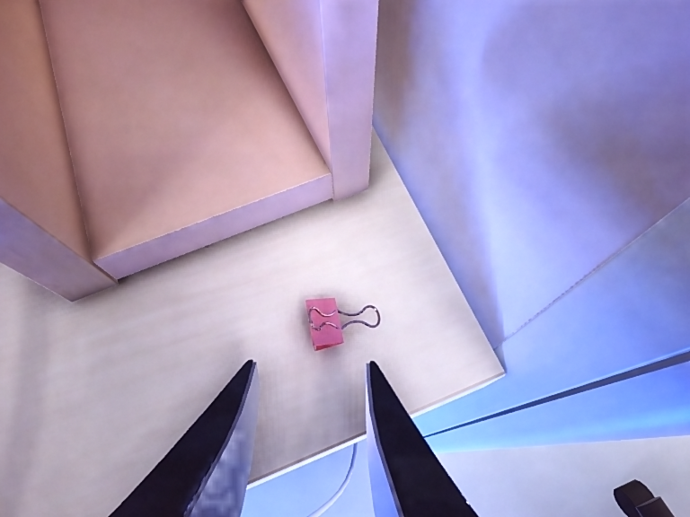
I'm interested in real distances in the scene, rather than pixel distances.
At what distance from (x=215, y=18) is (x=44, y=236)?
11.6 cm

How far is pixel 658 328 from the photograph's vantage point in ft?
0.233

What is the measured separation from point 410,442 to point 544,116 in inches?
2.64

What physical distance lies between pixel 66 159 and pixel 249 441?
115 millimetres

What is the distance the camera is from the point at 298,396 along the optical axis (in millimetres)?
131

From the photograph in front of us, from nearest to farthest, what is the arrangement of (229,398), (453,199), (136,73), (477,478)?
(229,398) → (453,199) → (136,73) → (477,478)

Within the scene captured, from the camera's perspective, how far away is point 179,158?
0.481 feet

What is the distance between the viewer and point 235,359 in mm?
136

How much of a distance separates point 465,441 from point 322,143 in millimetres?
158

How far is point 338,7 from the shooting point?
0.092 metres

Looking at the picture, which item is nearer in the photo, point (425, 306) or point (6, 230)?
point (6, 230)

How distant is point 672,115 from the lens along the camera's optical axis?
58 mm

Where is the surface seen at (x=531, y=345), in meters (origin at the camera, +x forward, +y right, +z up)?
(0.113, 0.049, -0.023)

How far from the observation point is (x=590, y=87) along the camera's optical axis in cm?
6.9

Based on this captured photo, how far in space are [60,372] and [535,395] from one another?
0.471 ft

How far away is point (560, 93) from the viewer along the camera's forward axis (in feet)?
0.248

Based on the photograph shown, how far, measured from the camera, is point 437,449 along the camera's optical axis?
280 mm

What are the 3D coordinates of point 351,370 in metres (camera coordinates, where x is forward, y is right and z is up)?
(0.134, 0.002, -0.035)

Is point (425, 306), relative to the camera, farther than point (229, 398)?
Yes

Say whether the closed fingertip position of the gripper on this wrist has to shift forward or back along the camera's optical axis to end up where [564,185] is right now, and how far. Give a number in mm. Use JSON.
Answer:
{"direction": "back", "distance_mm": 25}

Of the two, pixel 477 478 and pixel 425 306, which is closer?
pixel 425 306

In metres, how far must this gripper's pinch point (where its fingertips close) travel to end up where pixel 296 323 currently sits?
0.035

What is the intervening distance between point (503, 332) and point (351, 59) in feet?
0.291

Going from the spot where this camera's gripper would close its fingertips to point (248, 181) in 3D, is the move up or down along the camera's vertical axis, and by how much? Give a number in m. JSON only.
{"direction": "up", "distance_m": 0.056}

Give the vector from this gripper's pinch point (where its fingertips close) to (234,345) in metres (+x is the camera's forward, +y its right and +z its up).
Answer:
(0.030, -0.027, 0.003)

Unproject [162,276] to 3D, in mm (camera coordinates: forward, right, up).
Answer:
(148, -63, -6)

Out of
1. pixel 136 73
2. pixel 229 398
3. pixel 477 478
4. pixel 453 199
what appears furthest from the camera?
pixel 477 478
